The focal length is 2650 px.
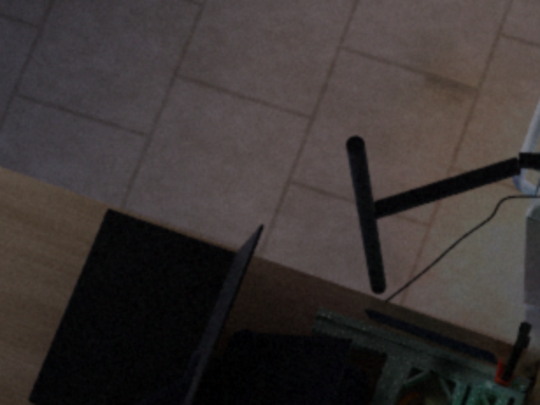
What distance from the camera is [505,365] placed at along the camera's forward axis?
450.3cm

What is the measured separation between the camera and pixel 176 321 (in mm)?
4606

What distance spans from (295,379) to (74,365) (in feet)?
1.368

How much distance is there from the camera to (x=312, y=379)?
4.422 meters

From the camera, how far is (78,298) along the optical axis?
4633 mm

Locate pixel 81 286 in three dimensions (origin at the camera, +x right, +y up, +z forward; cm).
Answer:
(-32.9, -14.7, 463.9)

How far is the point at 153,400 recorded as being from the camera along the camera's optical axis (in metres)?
4.430

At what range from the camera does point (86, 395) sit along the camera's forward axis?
4578 millimetres

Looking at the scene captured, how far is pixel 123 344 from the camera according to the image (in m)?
4.601

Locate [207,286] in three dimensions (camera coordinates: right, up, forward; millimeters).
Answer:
(-108, -146, 4620)

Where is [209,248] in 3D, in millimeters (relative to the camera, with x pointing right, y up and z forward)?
(-106, -80, 4641)

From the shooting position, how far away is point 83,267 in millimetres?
4651

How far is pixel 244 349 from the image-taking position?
4444mm
